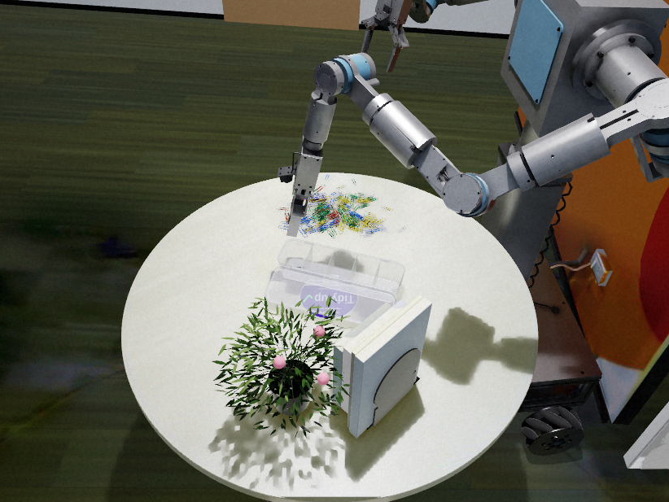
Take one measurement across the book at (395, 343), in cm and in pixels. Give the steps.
Real size ≈ 22.5 cm
Endpoints: (350, 406), (428, 300)
Size in pixels = √((428 − 350)² + (406 − 300)²) = 132 px
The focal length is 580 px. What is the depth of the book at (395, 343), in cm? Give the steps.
Distance from the camera = focal length × real size / size in pixels = 580 × 22.5 / 132 = 98.9 cm
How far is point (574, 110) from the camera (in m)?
1.172
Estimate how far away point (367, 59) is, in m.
1.029
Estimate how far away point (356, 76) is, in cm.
99.7
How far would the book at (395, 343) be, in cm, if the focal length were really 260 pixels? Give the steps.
Distance from the camera = focal length × real size / size in pixels = 260 × 22.5 / 132 = 44.3 cm
